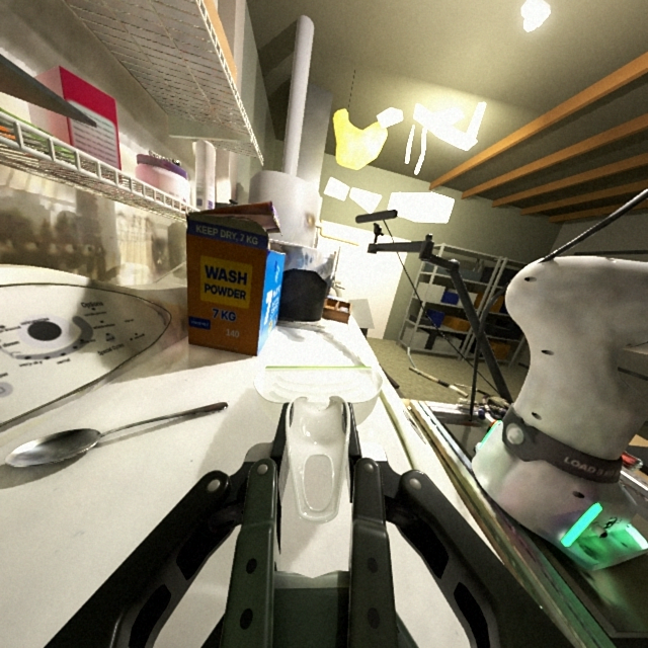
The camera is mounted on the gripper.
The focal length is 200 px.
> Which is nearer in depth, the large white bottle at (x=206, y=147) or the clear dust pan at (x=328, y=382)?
The clear dust pan.
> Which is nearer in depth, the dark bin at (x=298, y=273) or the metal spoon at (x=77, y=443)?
The metal spoon.
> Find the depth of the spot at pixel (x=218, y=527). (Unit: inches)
3.2 in or so.
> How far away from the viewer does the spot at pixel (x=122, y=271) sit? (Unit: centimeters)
69.4 cm from the camera.
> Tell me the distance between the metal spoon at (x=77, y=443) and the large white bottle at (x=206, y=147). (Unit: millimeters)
Roughly 734 mm in a straight line.
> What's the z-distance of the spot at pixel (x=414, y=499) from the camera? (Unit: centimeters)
I'd estimate 7.6 cm.
